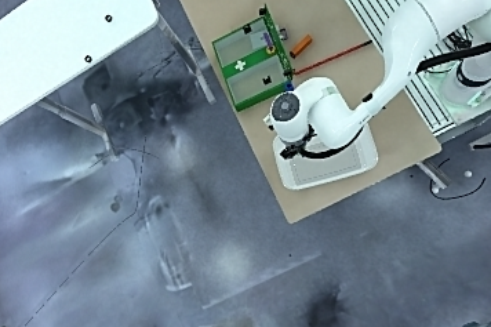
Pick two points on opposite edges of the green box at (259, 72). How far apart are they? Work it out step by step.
True size ≈ 32.7 cm
Endpoints: (241, 27), (269, 97)
Apparent size = √((269 − 241)² + (97 − 27)²) = 75 px
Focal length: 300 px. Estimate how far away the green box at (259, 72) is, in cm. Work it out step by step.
Distance = focal length × true size ÷ apparent size = 300 × 32.7 ÷ 75 = 130.8 cm
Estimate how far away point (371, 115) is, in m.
0.69
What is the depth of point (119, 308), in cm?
225.1
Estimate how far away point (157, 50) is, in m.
2.44
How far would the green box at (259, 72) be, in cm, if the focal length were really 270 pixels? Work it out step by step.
Distance = focal length × true size ÷ apparent size = 270 × 32.7 ÷ 75 = 117.7 cm
